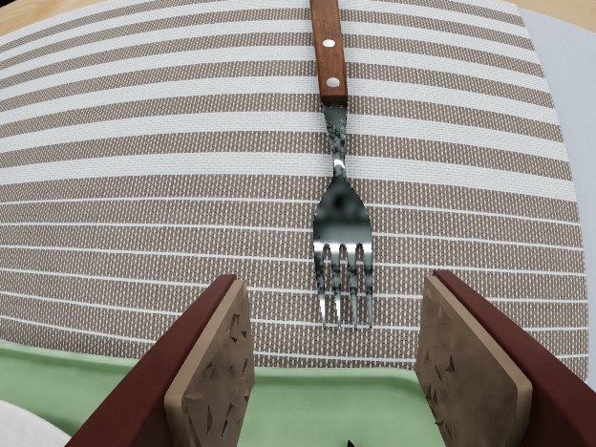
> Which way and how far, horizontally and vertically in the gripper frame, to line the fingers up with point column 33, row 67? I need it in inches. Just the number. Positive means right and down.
(-8.0, -4.6)
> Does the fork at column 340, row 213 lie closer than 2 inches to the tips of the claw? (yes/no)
No
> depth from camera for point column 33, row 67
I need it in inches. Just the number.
7.4
